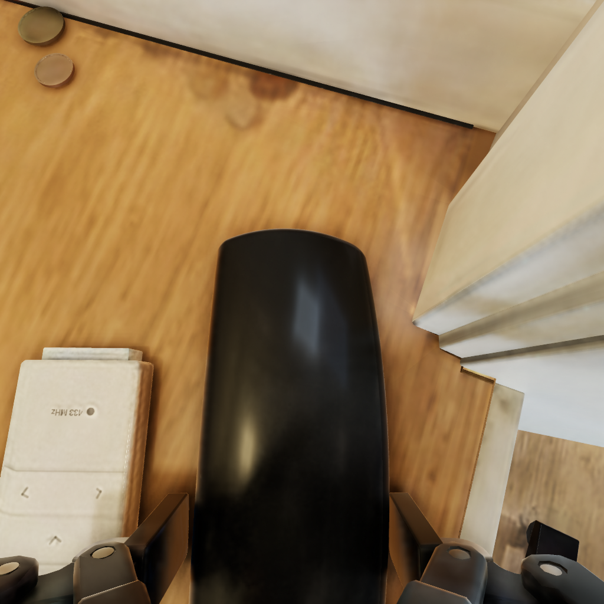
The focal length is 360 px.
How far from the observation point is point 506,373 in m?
0.13

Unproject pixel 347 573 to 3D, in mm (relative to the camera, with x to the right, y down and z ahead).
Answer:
(13, 80, 107)

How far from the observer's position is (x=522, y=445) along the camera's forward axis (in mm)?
829

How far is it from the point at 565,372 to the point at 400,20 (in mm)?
132

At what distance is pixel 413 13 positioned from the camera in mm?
129

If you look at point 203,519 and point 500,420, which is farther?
point 500,420

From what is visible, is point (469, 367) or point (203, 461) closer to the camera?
point (203, 461)

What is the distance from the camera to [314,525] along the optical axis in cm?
10.7

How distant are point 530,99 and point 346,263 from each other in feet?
0.23

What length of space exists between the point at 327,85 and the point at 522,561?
0.619 feet

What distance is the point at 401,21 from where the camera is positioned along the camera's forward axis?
133mm

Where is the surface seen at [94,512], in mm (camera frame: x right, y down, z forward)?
(-68, 69, 119)

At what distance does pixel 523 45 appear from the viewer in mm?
127

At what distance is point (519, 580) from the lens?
0.09 m

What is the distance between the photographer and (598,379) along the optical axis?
96mm

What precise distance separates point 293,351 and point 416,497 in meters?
0.07

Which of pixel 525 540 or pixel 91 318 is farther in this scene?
pixel 525 540
